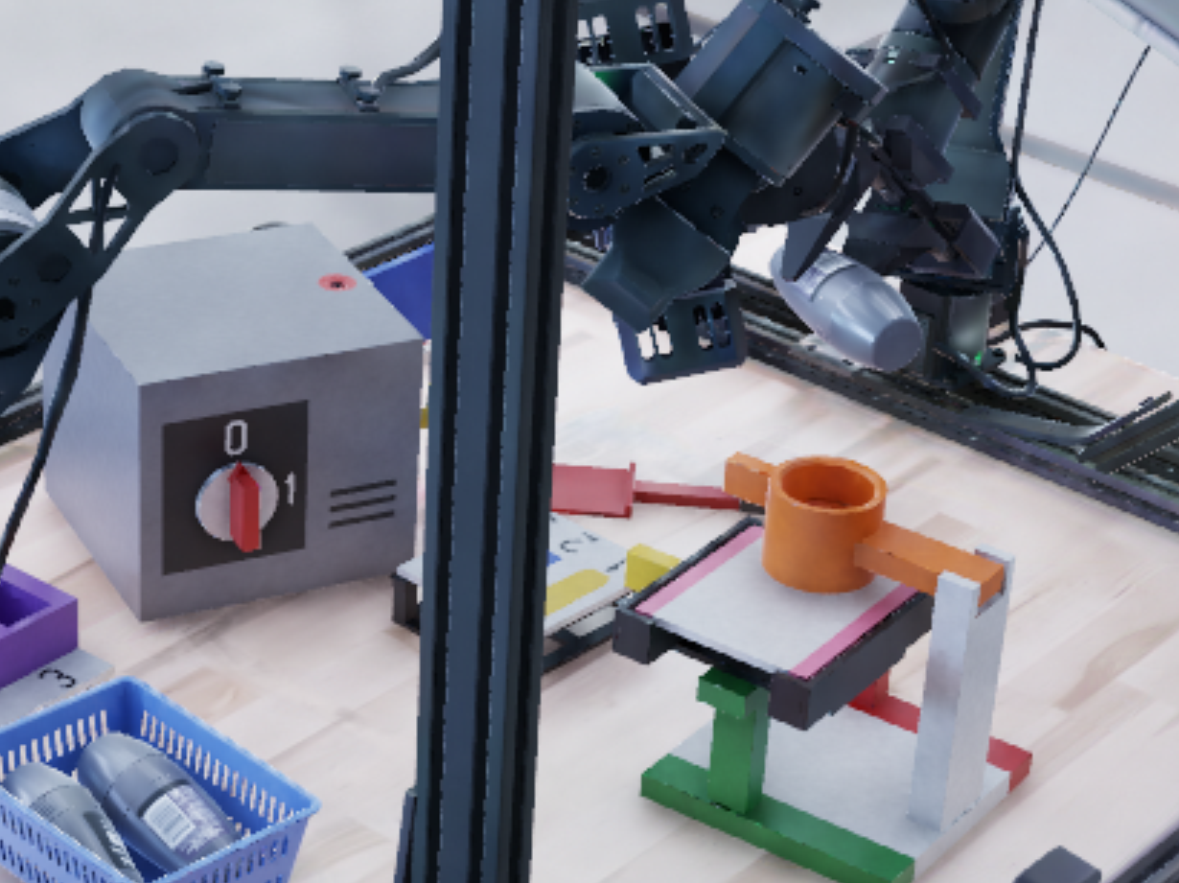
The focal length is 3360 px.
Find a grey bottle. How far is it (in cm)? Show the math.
Location: (818, 300)
Opposite edges: (793, 311), (839, 253)
Size in the image = √((839 − 793)² + (311 − 253)²) = 74 px
Real size ≈ 4.0 cm
Distance = focal length × real size ÷ size in the image = 3360 × 4.0 ÷ 74 = 181.6 cm
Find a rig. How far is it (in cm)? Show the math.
Location: (930, 766)
Opposite edges: (749, 842), (888, 523)
Size in the image = √((888 − 749)² + (842 − 523)²) = 348 px
Real size ≈ 17.7 cm
Distance = focal length × real size ÷ size in the image = 3360 × 17.7 ÷ 348 = 170.9 cm
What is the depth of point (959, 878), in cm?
170.2
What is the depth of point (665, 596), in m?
1.675
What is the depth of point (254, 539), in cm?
182.6
